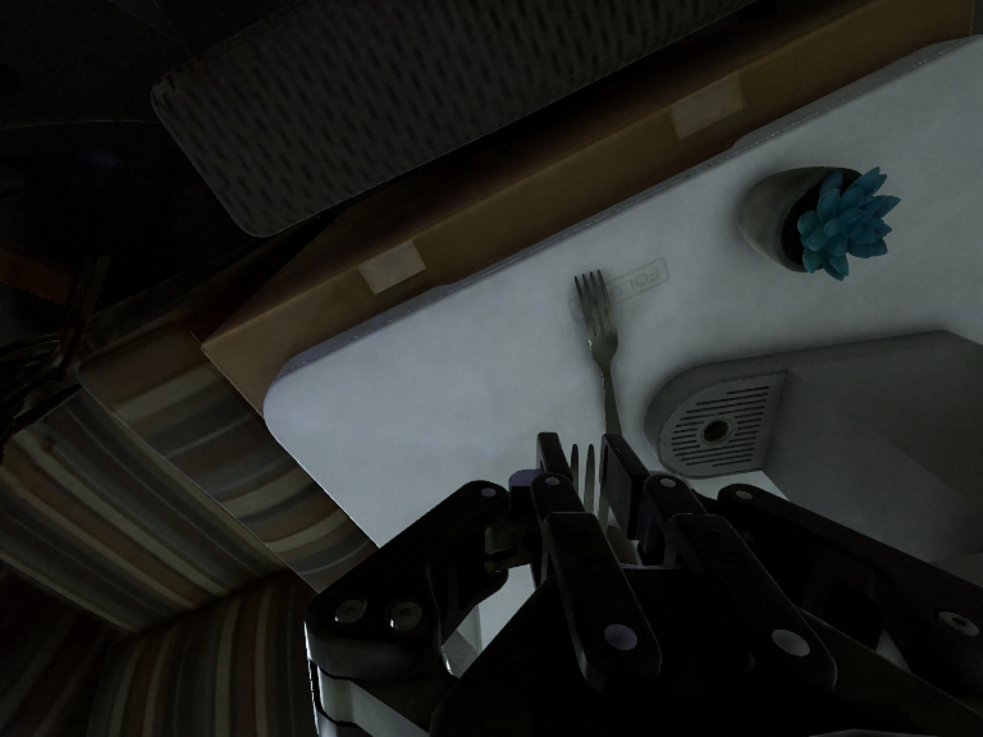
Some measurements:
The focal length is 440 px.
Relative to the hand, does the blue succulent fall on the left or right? right
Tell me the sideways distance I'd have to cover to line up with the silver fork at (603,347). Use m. right: 0.051
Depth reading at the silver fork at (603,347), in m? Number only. 0.333
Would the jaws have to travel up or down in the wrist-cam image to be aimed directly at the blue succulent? up
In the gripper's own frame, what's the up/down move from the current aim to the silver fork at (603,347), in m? up: 0.007
